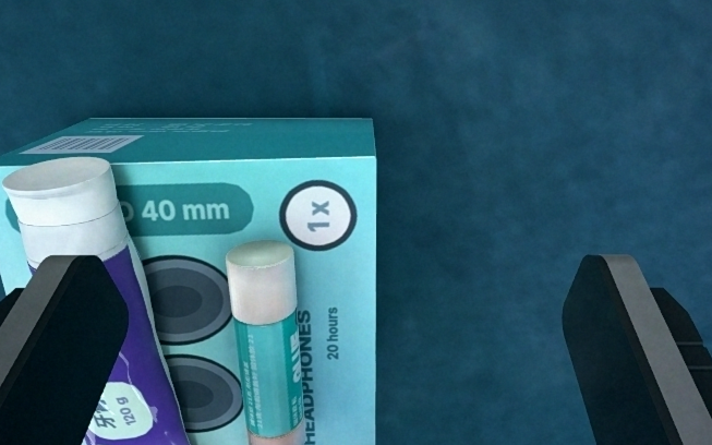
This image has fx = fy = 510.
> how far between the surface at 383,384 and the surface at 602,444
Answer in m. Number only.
0.286
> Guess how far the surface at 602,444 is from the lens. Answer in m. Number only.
0.082
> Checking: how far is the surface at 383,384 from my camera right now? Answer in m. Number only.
0.357
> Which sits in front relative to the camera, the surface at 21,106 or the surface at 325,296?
surface at 325,296
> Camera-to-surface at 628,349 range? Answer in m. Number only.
0.073
